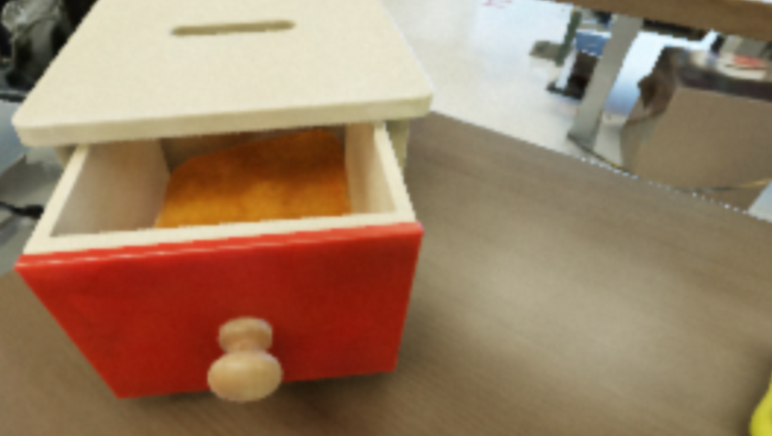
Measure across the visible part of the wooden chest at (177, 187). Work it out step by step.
Actual size ≈ 11.2 cm
Edges: (56, 190), (403, 183)
Size in the image = √((403 - 56)² + (190 - 183)²) = 347 px
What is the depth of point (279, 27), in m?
0.218
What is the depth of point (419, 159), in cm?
31.8
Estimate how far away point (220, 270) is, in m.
0.133
